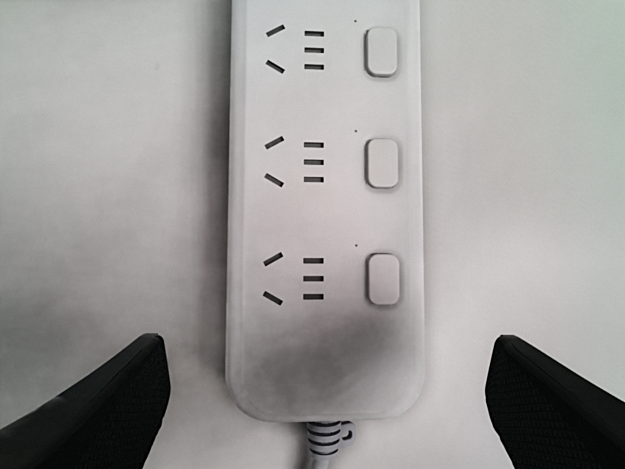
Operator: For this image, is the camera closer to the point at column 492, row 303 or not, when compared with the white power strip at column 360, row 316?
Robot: No
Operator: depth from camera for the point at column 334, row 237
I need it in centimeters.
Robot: Measured from the camera, the point at column 334, row 237 is 14.6 cm away.
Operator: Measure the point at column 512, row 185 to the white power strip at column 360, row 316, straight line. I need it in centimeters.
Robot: In the real scene, the point at column 512, row 185 and the white power strip at column 360, row 316 are separated by 9.5 cm, point to point.
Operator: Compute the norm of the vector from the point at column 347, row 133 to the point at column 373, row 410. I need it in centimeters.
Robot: The point at column 373, row 410 lies at a distance from the point at column 347, row 133 of about 9.9 cm.
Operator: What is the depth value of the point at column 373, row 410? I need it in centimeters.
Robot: The camera is separated from the point at column 373, row 410 by 14.2 cm.
